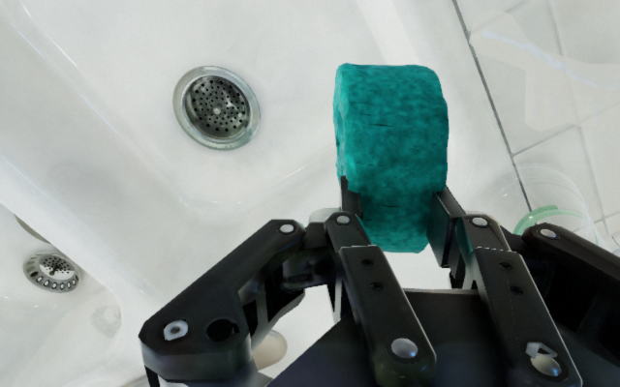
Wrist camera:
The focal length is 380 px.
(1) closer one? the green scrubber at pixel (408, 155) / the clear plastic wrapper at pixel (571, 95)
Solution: green scrubber
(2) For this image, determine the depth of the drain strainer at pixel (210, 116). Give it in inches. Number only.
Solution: 20.9
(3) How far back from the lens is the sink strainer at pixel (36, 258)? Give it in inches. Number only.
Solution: 24.3
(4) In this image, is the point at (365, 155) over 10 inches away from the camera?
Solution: No.
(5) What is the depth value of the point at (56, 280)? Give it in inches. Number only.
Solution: 25.5
